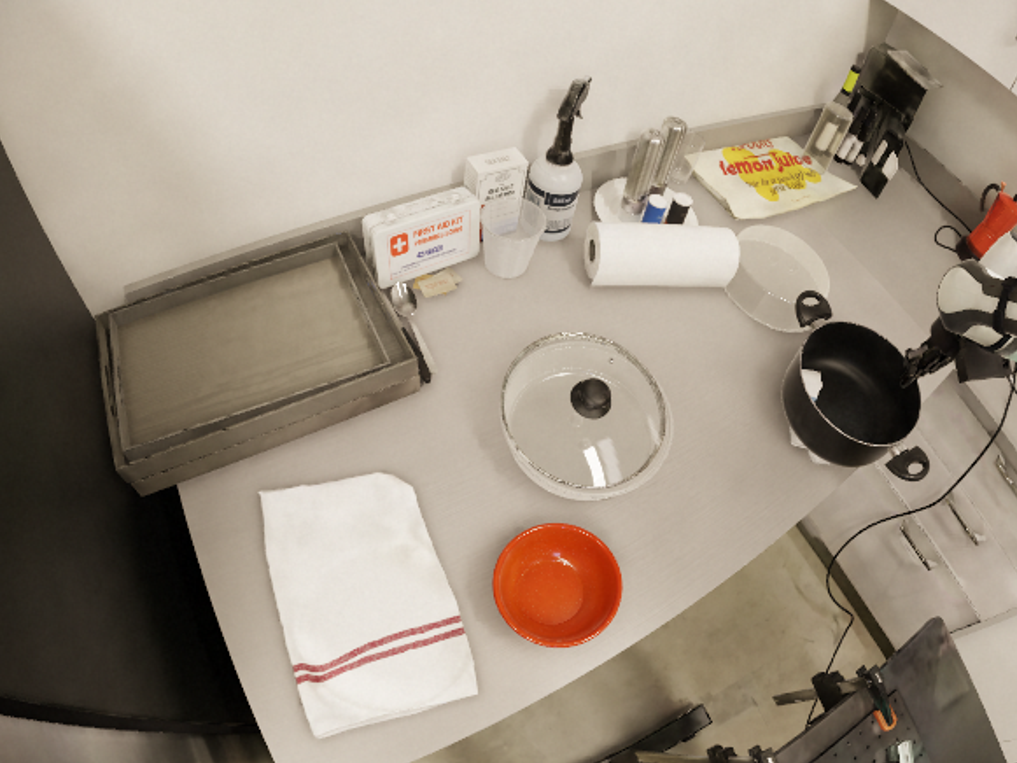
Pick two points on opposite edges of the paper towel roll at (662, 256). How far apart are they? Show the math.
Real size ≈ 11.2 cm
Edge pixels: (662, 224), (662, 285)
Size in pixels = 285 − 224 = 61 px
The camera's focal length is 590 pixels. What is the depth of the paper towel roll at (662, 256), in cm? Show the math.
Depth = focal length × real size ÷ size in pixels = 590 × 11.2 ÷ 61 = 108.3 cm
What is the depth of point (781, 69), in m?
1.267
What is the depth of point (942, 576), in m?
1.152
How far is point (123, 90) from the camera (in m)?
0.637
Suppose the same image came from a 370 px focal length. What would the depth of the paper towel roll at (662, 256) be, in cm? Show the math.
Depth = focal length × real size ÷ size in pixels = 370 × 11.2 ÷ 61 = 67.9 cm
